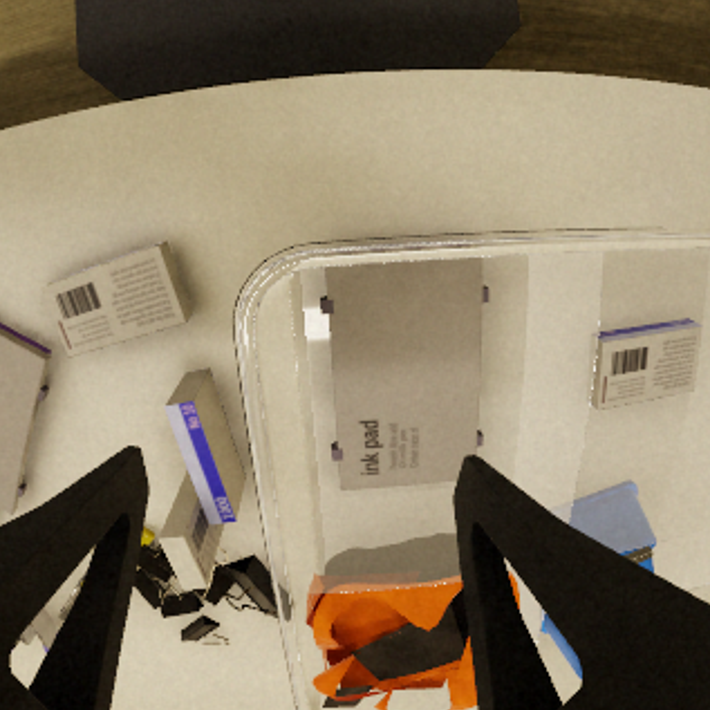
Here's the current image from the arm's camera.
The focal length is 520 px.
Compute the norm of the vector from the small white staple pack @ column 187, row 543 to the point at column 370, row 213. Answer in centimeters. About 13.3 cm
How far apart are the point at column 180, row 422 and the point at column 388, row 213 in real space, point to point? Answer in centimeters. About 10.4 cm
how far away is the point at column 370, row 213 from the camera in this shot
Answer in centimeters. About 18.3 cm
